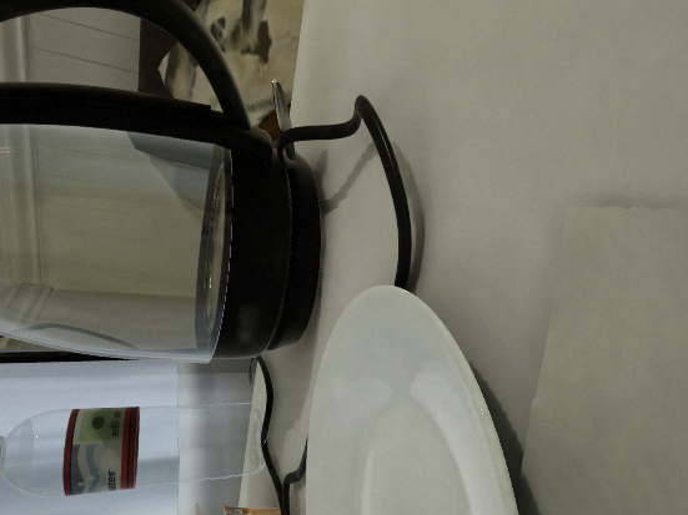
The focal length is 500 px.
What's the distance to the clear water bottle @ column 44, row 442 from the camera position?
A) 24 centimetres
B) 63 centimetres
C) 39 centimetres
C
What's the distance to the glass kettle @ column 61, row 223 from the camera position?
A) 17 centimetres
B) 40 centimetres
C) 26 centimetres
C
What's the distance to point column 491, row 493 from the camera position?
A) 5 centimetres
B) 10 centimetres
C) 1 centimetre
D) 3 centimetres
B
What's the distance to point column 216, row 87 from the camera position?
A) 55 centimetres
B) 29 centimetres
B
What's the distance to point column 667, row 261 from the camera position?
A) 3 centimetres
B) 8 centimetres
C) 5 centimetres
B
